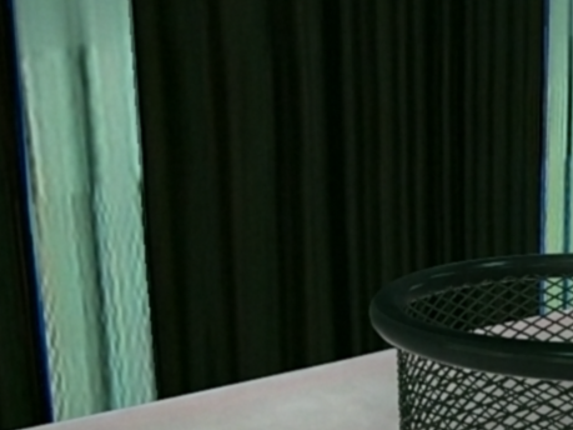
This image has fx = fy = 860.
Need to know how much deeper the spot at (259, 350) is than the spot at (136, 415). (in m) 0.349 m.
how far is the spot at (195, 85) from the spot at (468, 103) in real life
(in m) 0.296 m.
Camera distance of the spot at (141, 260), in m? 0.653 m.
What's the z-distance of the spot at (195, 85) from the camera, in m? 0.679 m.
